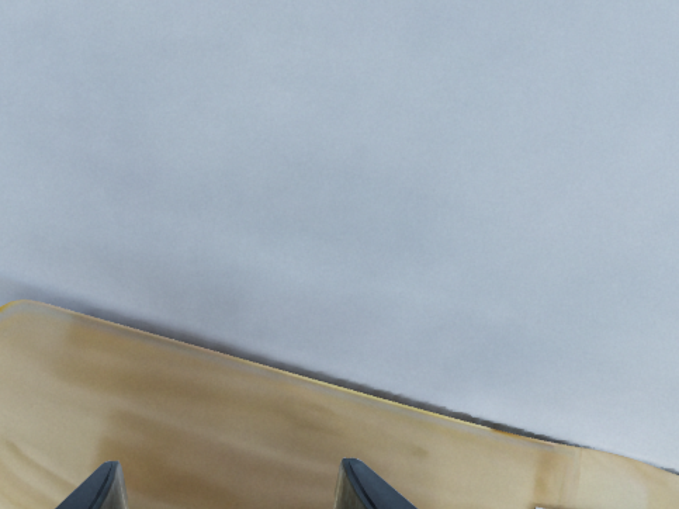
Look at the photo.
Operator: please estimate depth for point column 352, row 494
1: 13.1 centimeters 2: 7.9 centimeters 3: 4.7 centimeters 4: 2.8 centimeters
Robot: 2
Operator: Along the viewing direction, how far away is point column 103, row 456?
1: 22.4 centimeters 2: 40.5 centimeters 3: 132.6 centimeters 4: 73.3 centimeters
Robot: 2
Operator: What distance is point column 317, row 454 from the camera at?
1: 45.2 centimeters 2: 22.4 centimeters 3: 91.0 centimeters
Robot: 1
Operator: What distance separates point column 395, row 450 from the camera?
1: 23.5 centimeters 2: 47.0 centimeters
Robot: 2
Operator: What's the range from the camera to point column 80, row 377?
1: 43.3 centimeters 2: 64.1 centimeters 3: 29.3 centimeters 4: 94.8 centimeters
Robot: 1
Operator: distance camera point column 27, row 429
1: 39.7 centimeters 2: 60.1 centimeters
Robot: 1
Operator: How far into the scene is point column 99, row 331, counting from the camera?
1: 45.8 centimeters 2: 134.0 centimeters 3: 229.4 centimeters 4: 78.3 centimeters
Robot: 1
